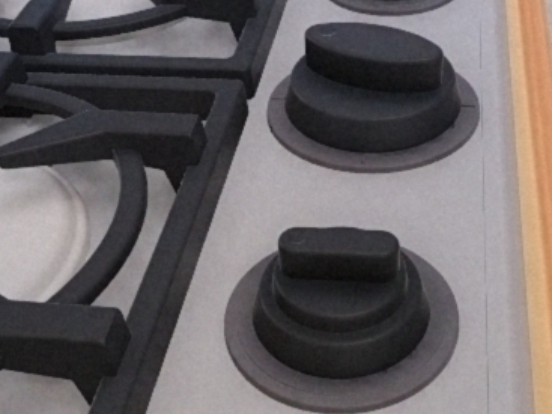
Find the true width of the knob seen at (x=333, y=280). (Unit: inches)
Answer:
Approximately 1.4 inches
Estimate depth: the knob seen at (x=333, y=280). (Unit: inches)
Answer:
Approximately 6.9 inches
